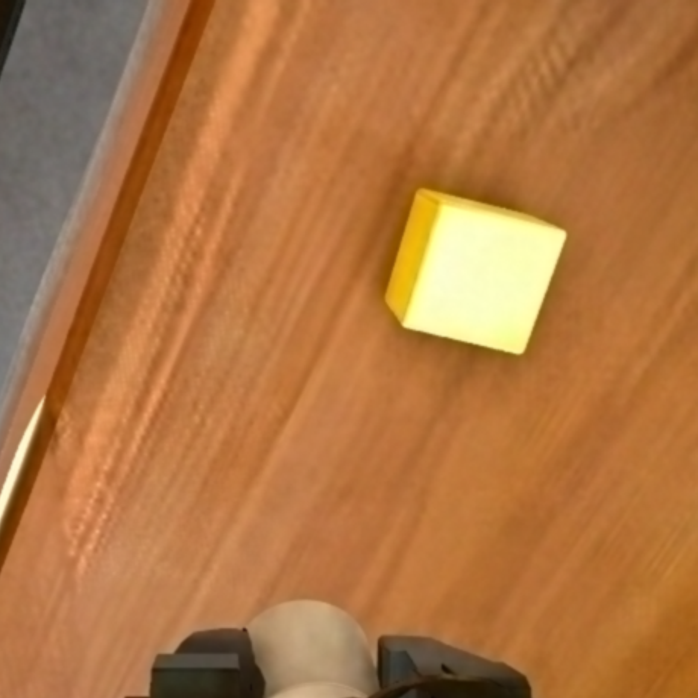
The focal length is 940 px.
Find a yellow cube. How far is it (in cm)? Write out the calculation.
Pixel: (459, 276)
Edges: (454, 338), (493, 206)
Apparent size = √((493 - 454)² + (338 - 206)²) = 138 px
Physical size ≈ 3.1 cm
Depth = focal length · physical size / apparent size = 940 · 3.1 / 138 = 21.1 cm
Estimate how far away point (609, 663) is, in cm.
28.6
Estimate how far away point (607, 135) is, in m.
0.229
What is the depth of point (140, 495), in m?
0.269
